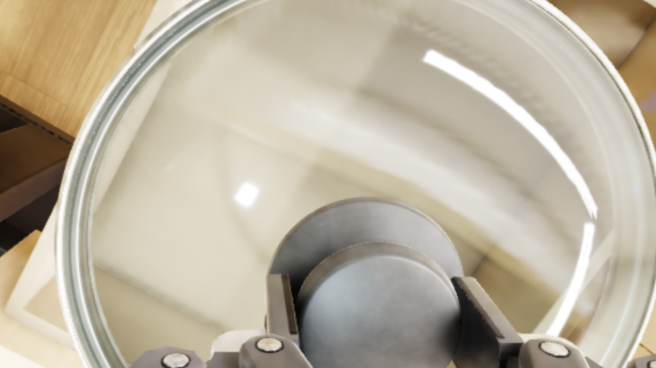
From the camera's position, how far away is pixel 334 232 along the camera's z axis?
0.538 ft

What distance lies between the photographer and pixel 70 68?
1.018 metres

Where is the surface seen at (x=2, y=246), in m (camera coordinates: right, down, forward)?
(-0.508, 0.097, 0.871)

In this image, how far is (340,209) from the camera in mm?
166

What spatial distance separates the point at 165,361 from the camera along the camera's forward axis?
4.31 inches

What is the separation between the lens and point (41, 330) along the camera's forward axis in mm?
294

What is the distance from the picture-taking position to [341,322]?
0.148 metres

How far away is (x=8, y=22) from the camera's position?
990 millimetres

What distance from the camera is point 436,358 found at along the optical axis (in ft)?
0.505

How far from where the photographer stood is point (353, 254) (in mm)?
149
